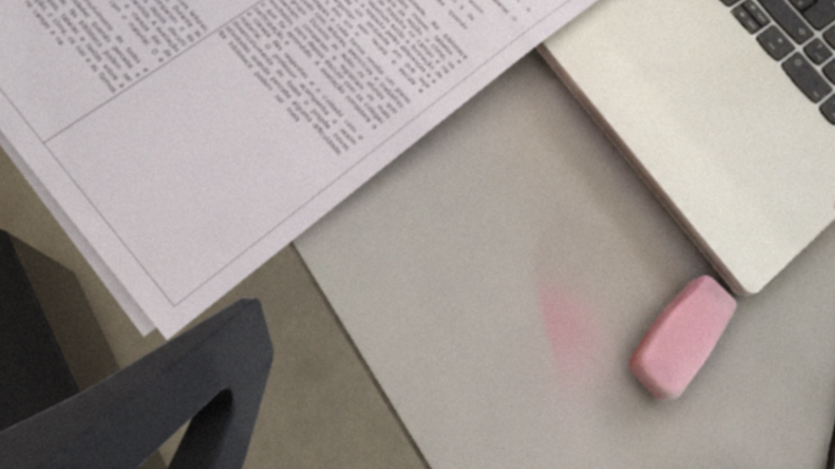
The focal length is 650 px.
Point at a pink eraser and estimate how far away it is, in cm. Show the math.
Location: (679, 321)
Edge pixels: (645, 388), (719, 285)
Span in the image = sqrt((719 - 645)**2 + (388 - 285)**2) = 127 px
Physical span ~ 6.1 cm
Depth = focal length * physical span / span in the image = 650 * 6.1 / 127 = 31.2 cm
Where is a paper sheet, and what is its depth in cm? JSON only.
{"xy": [128, 307], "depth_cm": 27.9}
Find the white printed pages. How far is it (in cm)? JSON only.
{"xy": [192, 66], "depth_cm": 31.4}
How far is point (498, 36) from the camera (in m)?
0.339
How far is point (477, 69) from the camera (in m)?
0.331
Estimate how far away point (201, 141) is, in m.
0.303
